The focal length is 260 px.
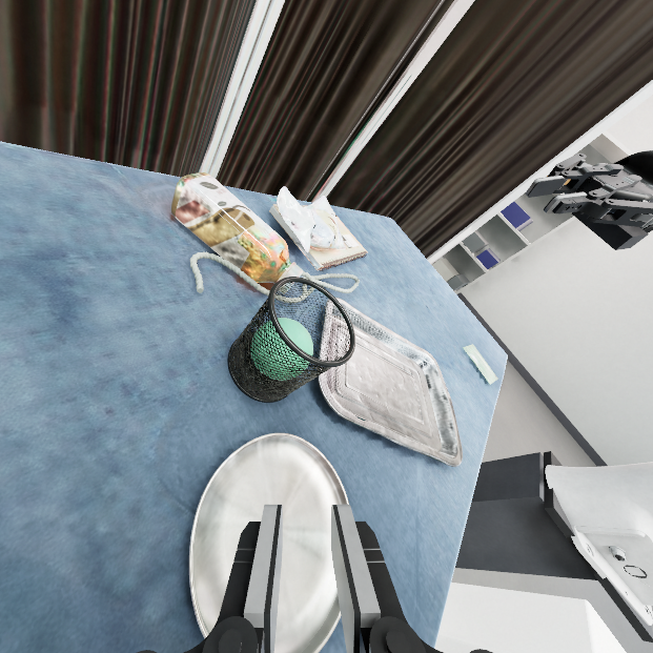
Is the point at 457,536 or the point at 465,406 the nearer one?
the point at 457,536

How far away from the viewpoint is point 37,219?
0.667 ft

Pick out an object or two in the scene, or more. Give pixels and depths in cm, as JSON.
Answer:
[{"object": "drink bottle", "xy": [210, 222], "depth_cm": 28.9}, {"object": "rectangular metal tray", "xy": [404, 407], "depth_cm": 39.7}, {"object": "black mesh pen cup", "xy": [281, 392], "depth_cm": 24.1}, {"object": "braided cord", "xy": [224, 263], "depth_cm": 30.9}]

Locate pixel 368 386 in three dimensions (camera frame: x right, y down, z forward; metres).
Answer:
(0.053, 0.082, 0.371)

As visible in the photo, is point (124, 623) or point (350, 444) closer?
point (124, 623)

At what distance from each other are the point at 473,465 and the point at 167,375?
45.3 cm

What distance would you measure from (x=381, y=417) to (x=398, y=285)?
14.83 inches

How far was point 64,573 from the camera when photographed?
0.127 m

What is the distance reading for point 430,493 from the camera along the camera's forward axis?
33.9 centimetres

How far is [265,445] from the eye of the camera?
0.230 meters

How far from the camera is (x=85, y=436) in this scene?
0.157m

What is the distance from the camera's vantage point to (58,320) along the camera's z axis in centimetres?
17.8

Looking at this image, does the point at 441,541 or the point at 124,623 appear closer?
the point at 124,623

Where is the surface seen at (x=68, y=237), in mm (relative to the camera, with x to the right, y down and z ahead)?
(-239, -83, 213)

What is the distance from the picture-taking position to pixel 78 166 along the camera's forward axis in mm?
257

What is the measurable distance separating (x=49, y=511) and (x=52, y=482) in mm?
15

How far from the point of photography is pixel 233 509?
0.192m

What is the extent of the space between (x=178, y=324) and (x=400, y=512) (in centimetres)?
30.4
